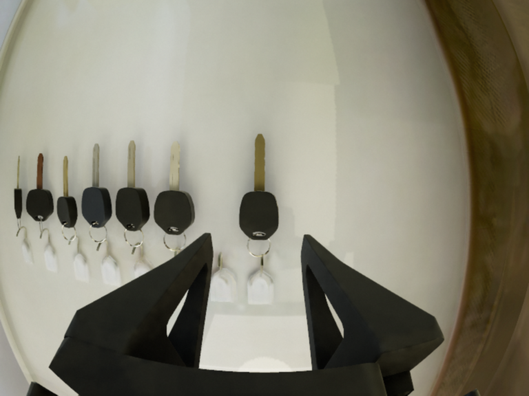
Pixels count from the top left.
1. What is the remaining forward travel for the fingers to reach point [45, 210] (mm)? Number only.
71
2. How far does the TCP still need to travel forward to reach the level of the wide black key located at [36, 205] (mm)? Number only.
70
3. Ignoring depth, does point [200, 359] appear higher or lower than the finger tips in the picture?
lower
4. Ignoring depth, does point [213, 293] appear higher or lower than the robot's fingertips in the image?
lower
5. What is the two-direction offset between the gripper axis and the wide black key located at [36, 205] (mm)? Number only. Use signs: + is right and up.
(-248, -23)
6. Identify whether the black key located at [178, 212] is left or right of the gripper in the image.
left
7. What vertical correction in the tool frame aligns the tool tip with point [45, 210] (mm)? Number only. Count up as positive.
-30
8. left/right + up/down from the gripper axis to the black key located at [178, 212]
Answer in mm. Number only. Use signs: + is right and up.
(-64, -25)
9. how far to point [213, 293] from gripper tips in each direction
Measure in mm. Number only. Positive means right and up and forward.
(-41, -97, 41)
